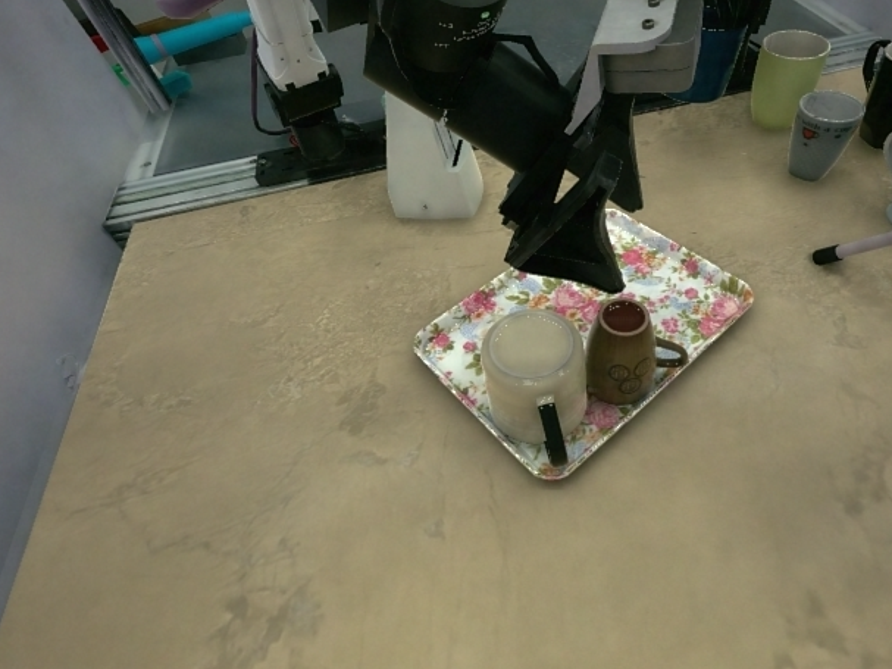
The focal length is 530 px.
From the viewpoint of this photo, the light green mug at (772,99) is 70.8 cm away.
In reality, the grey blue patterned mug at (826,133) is 6.7 cm wide.
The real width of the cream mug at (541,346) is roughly 8.4 cm.
